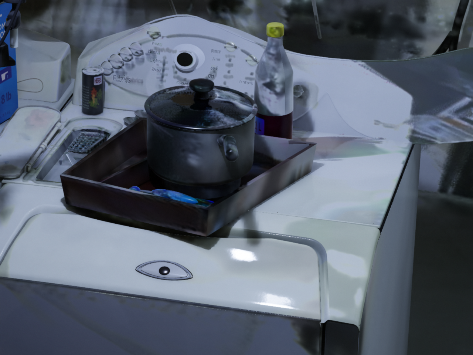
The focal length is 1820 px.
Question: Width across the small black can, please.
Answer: 0.04 m

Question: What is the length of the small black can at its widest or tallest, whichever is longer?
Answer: 0.10 m

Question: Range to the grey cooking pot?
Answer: 3.14 m

